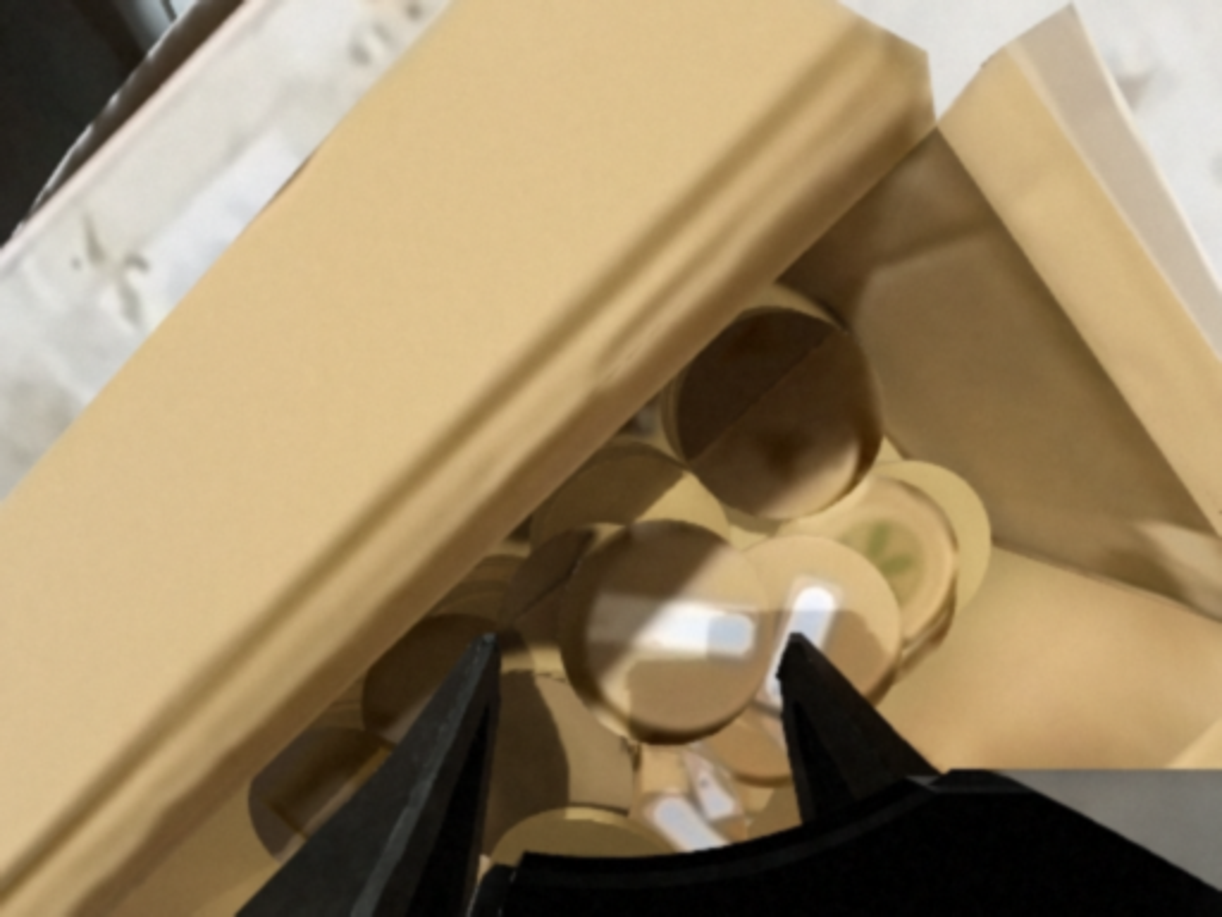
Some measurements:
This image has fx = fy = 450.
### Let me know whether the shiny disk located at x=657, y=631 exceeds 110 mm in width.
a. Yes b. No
b

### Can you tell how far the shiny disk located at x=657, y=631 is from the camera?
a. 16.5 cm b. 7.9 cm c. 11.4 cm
c

